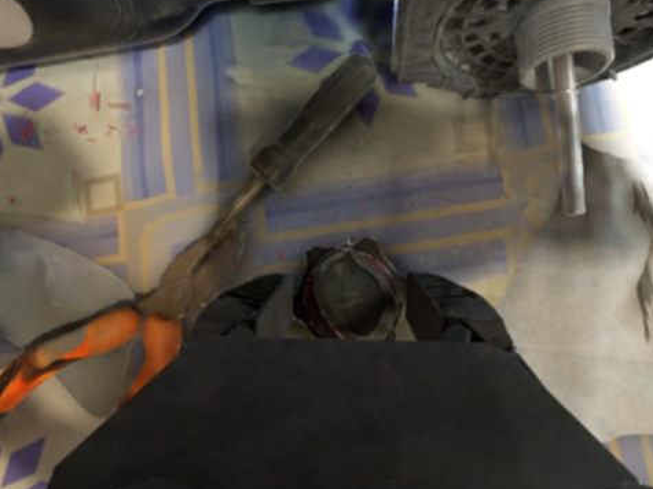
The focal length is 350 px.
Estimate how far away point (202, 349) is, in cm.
8.0
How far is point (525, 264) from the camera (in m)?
0.21
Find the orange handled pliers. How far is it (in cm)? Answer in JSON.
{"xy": [33, 366], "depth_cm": 17.8}
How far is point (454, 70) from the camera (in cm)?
19.6
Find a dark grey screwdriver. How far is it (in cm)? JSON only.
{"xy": [347, 89], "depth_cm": 20.4}
